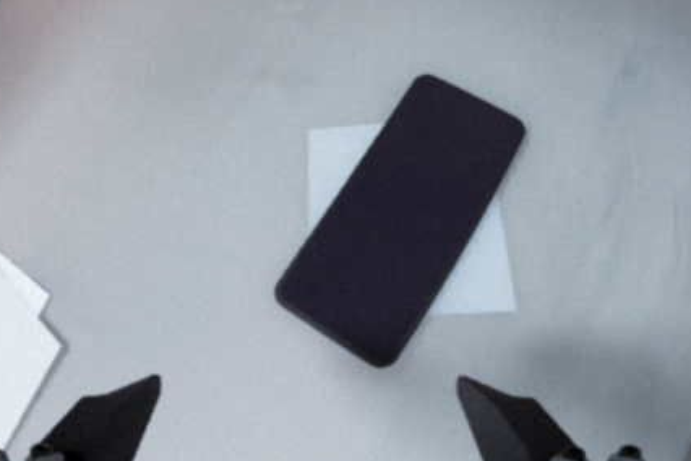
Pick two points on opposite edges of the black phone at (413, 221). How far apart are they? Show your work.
Physical size ≈ 6.9 cm
Edges: (348, 178), (462, 254)
Apparent size = √((462 − 348)² + (254 − 178)²) = 137 px
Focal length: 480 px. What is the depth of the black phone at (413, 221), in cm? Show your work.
Distance from the camera = focal length × physical size / apparent size = 480 × 6.9 / 137 = 24.2 cm
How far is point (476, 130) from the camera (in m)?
0.242
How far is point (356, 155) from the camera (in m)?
0.258
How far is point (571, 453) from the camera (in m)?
0.080
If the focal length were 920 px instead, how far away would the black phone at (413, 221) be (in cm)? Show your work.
Distance from the camera = focal length × physical size / apparent size = 920 × 6.9 / 137 = 46.3 cm
